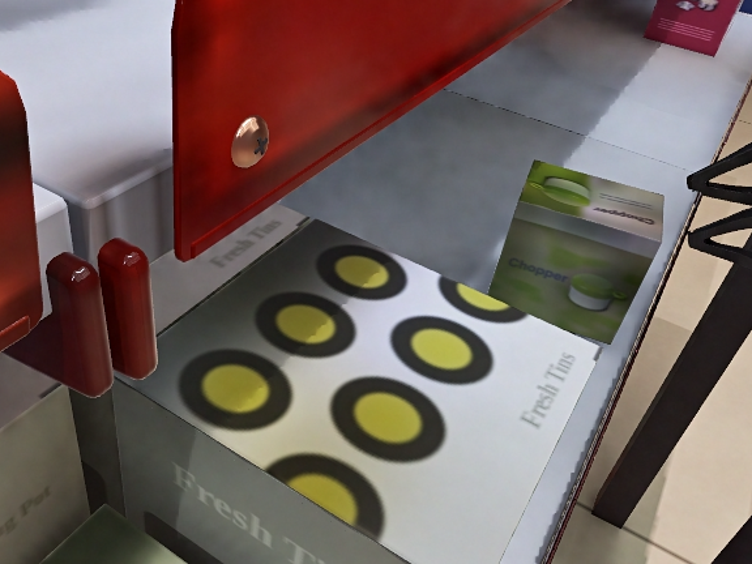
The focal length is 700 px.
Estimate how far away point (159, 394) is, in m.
0.220
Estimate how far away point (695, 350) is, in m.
1.050
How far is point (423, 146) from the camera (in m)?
0.865
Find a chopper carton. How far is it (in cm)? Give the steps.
Pixel: (597, 266)
Edge pixels: (509, 227), (645, 273)
Size in pixels = sqrt((645 - 509)**2 + (273 - 227)**2) = 144 px
Real size ~ 11.1 cm
Distance from the camera = focal length * real size / size in pixels = 700 * 11.1 / 144 = 54.0 cm
